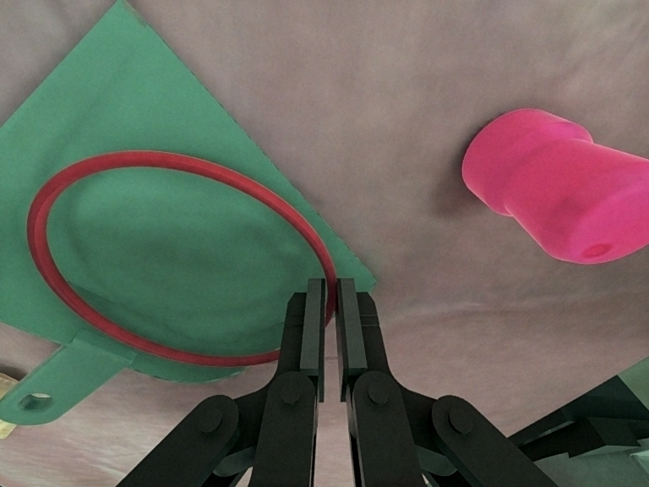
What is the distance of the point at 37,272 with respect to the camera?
0.122 m

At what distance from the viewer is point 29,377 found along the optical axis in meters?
0.130

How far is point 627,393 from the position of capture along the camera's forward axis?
1.129ft

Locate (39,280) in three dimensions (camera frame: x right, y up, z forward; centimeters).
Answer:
(-13.3, -1.7, 12.2)

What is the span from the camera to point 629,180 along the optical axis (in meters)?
0.055

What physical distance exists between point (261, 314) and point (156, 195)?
0.082 metres

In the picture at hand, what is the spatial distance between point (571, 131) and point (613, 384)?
475 millimetres

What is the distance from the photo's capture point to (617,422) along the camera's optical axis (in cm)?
29.0

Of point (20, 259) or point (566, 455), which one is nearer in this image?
point (20, 259)

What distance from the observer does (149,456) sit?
2.19 inches

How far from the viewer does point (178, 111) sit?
0.085 metres

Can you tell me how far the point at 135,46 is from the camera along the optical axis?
75 millimetres

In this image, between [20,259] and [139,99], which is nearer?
[139,99]

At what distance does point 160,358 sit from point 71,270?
6.4cm

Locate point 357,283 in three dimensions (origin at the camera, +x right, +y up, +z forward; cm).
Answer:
(1.7, -2.1, 13.8)

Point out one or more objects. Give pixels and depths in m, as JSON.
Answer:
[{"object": "small pink cylinder", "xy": [541, 172], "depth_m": 0.070}, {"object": "red ring", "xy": [36, 244], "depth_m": 0.091}]

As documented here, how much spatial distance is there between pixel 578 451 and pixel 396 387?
39.4cm

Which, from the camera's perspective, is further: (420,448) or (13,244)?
(13,244)
